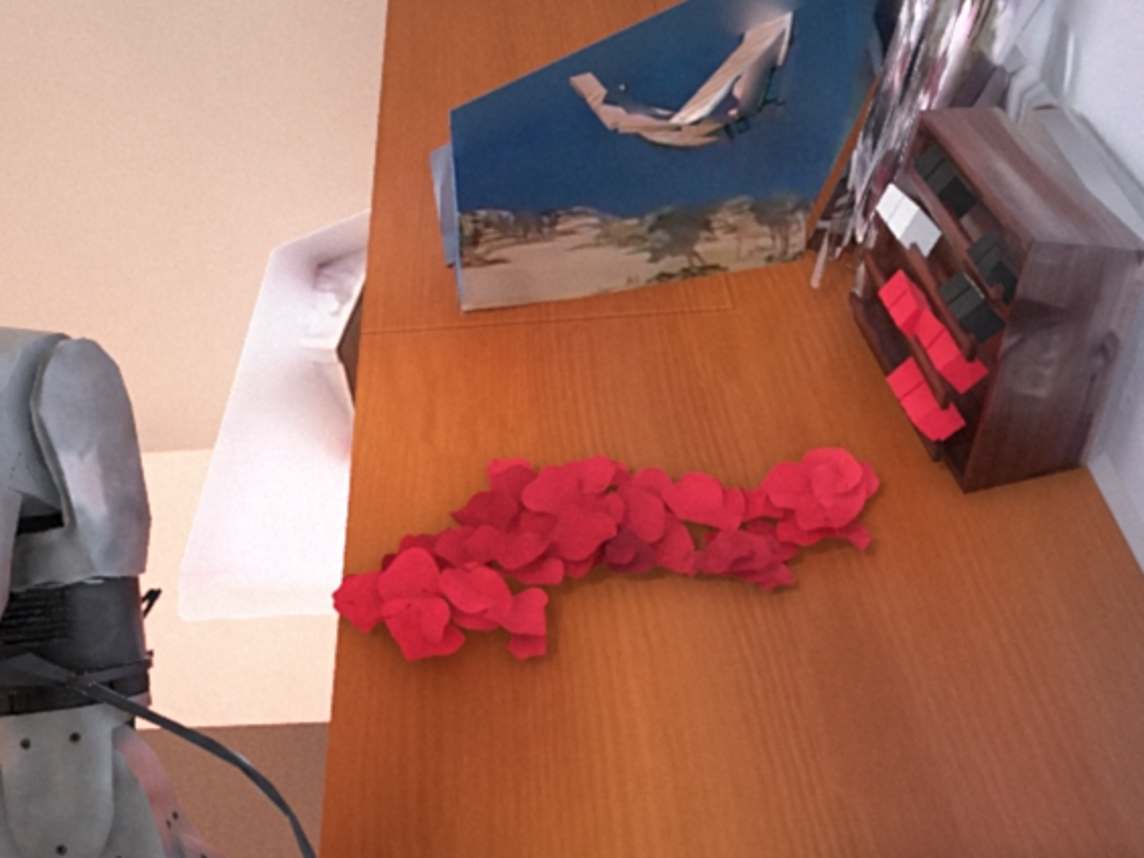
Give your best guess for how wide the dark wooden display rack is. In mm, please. ~189 mm.
